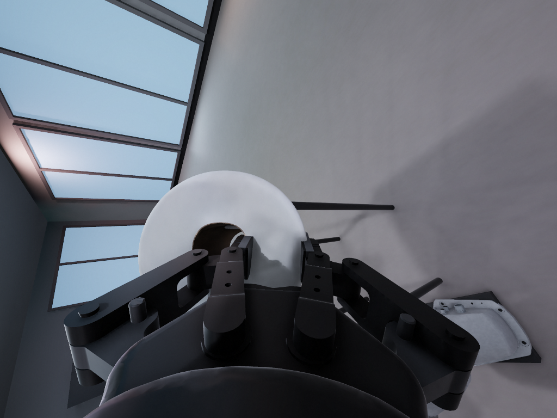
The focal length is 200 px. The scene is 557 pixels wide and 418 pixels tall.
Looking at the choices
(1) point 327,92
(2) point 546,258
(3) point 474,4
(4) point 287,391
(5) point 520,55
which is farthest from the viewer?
(1) point 327,92

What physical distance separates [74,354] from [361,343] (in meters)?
0.090

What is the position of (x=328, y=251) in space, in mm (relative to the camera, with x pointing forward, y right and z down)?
(1087, 274, 235)

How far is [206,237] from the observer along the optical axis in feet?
0.516

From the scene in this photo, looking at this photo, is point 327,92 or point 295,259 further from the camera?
point 327,92

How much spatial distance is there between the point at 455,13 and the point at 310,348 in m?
1.084

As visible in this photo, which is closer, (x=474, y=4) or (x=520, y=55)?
(x=520, y=55)

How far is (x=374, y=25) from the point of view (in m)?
0.881

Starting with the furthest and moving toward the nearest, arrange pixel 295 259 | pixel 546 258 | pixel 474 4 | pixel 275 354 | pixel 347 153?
pixel 347 153
pixel 474 4
pixel 546 258
pixel 295 259
pixel 275 354

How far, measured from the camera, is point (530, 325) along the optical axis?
0.529 meters

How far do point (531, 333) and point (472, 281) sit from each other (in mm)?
156

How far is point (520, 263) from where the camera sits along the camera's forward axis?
21.39 inches

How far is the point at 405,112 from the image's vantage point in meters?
0.777

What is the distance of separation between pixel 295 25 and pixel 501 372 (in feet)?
6.337

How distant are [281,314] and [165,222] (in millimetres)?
110

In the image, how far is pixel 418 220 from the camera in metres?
0.741

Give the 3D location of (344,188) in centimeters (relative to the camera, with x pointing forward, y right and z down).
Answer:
(100.6, 33.5, -10.7)

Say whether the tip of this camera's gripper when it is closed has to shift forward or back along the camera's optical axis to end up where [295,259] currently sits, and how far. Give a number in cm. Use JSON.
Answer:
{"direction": "back", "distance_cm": 2.0}

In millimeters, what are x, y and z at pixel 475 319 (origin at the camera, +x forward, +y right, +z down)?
(544, 544, 304)

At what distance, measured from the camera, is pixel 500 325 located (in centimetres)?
52.5

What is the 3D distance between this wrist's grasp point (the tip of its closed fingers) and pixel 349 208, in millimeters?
530

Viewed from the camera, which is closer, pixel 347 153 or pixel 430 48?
pixel 430 48

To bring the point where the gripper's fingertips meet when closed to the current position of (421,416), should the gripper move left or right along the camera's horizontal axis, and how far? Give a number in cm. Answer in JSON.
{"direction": "right", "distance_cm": 3.4}

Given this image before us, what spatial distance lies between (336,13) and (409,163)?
36.54 inches

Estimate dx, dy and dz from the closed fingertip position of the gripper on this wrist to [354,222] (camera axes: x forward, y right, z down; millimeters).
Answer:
(802, 371, 37)

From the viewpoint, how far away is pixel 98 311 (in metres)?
0.066

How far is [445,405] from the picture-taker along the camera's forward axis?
0.210ft
